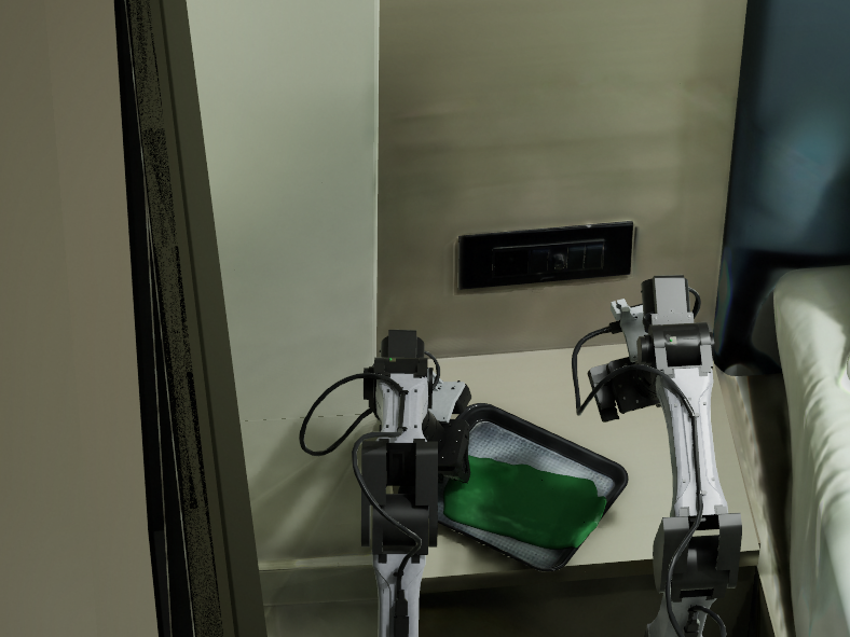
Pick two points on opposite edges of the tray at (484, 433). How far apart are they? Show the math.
Physical size ≈ 25.0 cm
Edges: (457, 416), (619, 496)
Size in pixels = √((619 - 457)² + (496 - 416)²) = 181 px
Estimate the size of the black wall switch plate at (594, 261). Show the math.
Physical size ≈ 23.2 cm
Edges: (458, 262), (632, 247)
Size in pixels = √((632 - 458)² + (262 - 247)²) = 175 px
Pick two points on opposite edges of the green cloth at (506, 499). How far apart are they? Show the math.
Physical size ≈ 21.2 cm
Edges: (445, 485), (599, 521)
Size in pixels = √((599 - 445)² + (521 - 485)²) = 158 px
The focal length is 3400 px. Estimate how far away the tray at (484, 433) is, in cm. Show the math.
Distance = focal length × physical size / size in pixels = 3400 × 25.0 / 181 = 469.6 cm
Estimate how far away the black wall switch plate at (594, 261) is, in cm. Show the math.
Distance = focal length × physical size / size in pixels = 3400 × 23.2 / 175 = 450.7 cm
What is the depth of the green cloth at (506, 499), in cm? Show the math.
Distance = focal length × physical size / size in pixels = 3400 × 21.2 / 158 = 456.2 cm
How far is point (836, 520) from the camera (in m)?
4.214
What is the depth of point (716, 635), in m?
4.528
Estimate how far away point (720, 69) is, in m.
4.310
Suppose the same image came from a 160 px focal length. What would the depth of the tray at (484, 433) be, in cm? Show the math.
Distance = focal length × physical size / size in pixels = 160 × 25.0 / 181 = 22.1 cm
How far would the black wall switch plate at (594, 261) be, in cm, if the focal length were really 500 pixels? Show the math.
Distance = focal length × physical size / size in pixels = 500 × 23.2 / 175 = 66.3 cm
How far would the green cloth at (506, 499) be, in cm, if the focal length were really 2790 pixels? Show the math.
Distance = focal length × physical size / size in pixels = 2790 × 21.2 / 158 = 374.4 cm
